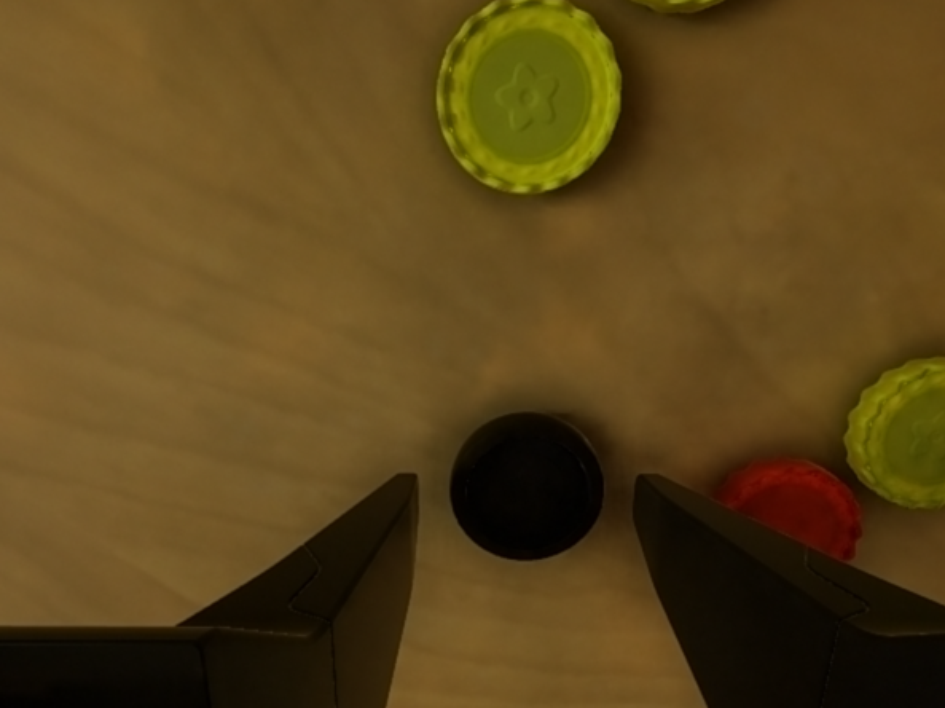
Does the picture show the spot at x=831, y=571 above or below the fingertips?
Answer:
below
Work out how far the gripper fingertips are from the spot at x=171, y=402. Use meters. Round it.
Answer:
approximately 0.08 m
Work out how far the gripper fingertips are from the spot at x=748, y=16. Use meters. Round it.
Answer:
approximately 0.10 m
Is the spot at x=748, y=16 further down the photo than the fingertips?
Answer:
no
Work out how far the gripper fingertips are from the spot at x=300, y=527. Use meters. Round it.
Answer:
approximately 0.05 m
